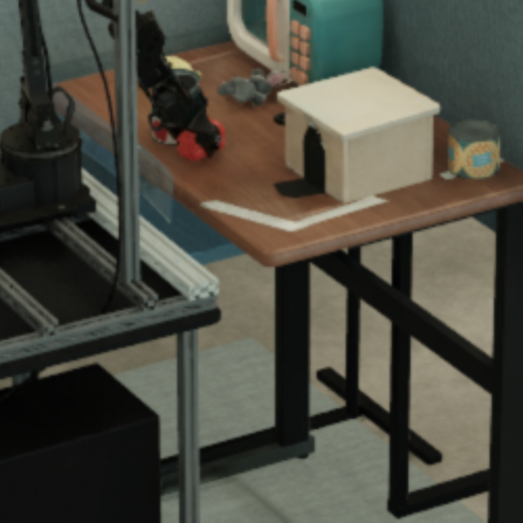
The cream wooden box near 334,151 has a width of 0.18 m.
